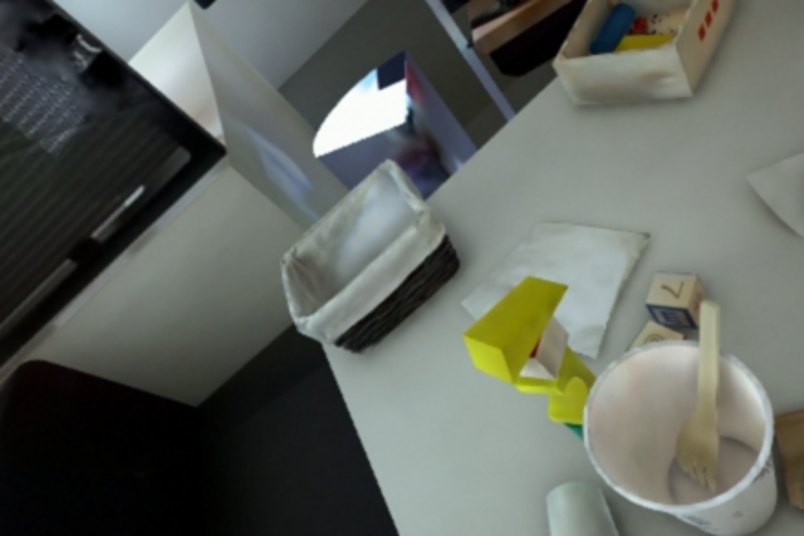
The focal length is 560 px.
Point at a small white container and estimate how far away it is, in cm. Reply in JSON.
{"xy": [572, 531], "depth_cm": 34.8}
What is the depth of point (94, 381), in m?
1.091
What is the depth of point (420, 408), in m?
0.531
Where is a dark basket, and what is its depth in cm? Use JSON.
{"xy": [330, 304], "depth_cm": 55.2}
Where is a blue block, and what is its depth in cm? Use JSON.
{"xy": [610, 33], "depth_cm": 61.3}
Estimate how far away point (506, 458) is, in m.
0.451
